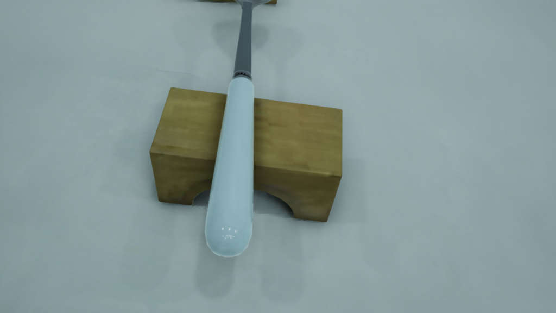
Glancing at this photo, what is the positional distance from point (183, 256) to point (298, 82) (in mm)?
95

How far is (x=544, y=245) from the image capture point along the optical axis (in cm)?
17.2

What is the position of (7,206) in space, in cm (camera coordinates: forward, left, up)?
(16.2, 9.1, -1.7)

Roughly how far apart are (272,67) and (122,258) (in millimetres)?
108

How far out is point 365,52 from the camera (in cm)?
23.1

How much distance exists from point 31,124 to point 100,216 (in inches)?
2.07

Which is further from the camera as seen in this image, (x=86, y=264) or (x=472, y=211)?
(x=472, y=211)

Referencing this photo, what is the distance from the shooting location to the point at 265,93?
207 mm

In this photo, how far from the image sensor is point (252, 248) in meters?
0.161

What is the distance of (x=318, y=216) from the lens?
6.53 inches

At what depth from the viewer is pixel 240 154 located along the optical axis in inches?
5.32

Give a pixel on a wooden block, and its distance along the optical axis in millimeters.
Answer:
(312,170), 147 millimeters

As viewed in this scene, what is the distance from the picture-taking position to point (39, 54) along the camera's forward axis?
210 mm

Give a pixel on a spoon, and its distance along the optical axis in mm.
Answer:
(239, 156), 134 mm

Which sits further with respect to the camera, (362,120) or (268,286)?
(362,120)

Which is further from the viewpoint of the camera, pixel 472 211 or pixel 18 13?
pixel 18 13

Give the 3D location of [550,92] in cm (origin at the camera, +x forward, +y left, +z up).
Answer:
(22.5, -12.7, 3.0)

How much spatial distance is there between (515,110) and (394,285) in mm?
109

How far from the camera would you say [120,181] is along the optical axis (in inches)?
6.80
